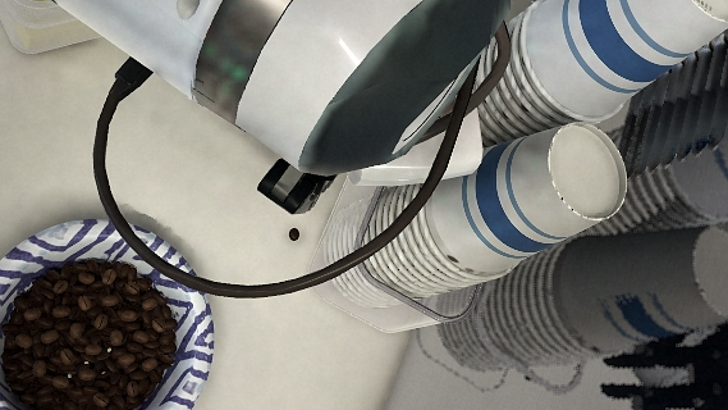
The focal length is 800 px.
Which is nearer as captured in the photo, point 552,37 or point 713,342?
point 713,342

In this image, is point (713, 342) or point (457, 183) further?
point (457, 183)

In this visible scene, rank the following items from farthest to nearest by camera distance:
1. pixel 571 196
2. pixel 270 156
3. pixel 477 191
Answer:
1. pixel 270 156
2. pixel 477 191
3. pixel 571 196

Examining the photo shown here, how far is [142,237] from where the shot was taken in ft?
1.800

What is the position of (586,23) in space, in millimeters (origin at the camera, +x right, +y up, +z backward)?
(130, 106, -458)

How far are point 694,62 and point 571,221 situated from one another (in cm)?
16.9

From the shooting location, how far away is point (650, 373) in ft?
1.316

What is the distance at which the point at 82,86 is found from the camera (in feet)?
1.950

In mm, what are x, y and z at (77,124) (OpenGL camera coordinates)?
(-206, 58, -586)

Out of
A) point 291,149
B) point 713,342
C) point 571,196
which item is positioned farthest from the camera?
point 571,196

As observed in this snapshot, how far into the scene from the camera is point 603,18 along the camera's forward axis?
44.8cm

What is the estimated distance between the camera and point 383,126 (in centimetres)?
25.7

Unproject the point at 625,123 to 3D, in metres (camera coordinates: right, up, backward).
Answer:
(0.182, 0.057, -0.550)

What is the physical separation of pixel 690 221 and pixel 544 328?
0.117 meters

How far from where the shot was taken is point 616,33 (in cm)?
44.5

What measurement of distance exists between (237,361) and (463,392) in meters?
0.169

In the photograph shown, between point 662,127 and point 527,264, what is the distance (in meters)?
0.131

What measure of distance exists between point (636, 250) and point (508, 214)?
0.260 feet

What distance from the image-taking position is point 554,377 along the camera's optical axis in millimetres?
468

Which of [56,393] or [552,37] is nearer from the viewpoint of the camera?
[552,37]

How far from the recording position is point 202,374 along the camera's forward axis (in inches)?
21.45

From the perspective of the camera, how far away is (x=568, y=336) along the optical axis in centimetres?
47.7

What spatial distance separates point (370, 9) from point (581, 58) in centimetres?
26.3
